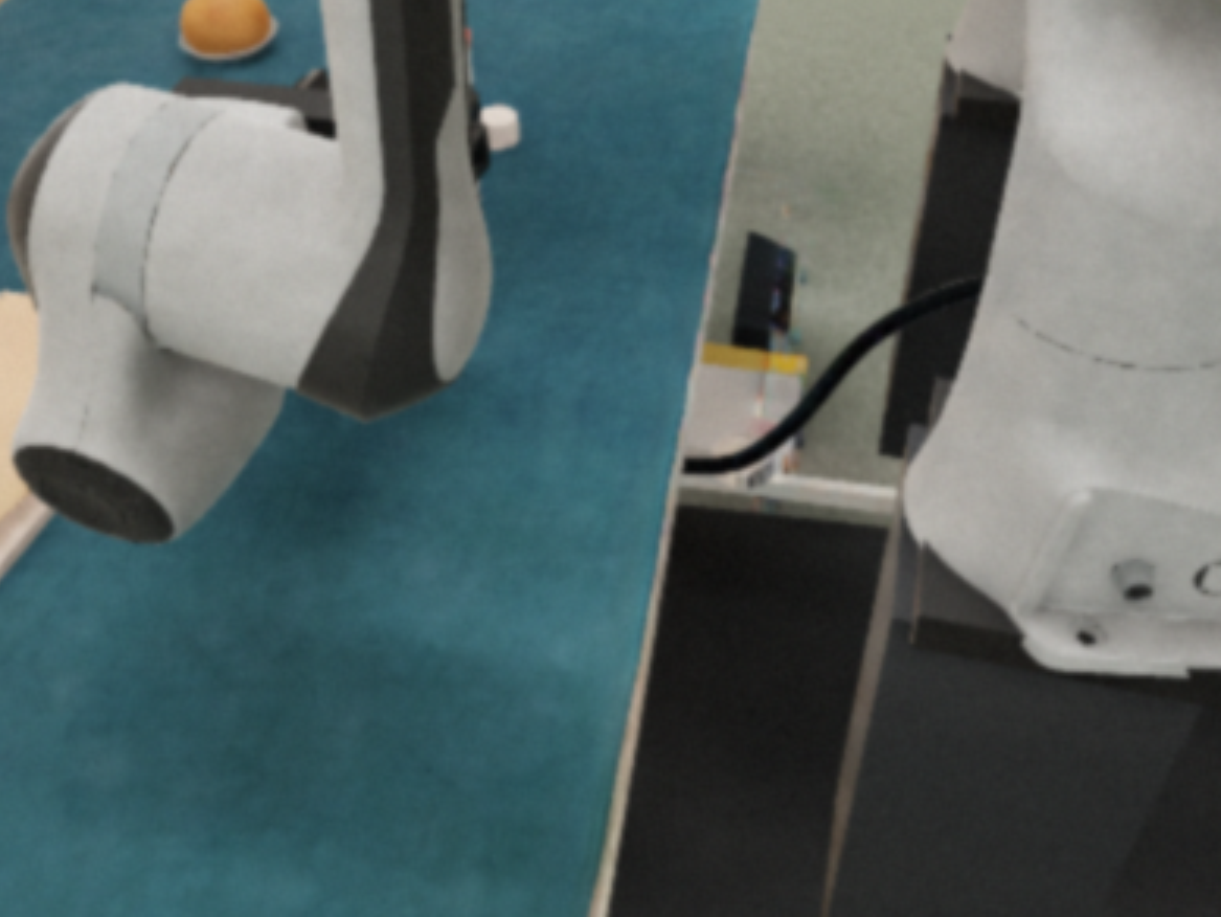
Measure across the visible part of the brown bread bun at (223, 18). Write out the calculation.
Real span ≈ 7.3 cm
Edge pixels: (182, 18), (269, 18)
Span in the image = 269 − 182 = 87 px
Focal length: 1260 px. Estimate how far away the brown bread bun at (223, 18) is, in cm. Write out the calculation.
Distance from the camera = focal length × real span / span in the image = 1260 × 7.3 / 87 = 105.7 cm
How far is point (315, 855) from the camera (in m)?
0.516
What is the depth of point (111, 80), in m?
1.069
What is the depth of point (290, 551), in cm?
64.6
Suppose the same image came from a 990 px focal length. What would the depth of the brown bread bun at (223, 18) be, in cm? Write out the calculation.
Distance from the camera = focal length × real span / span in the image = 990 × 7.3 / 87 = 83.1 cm
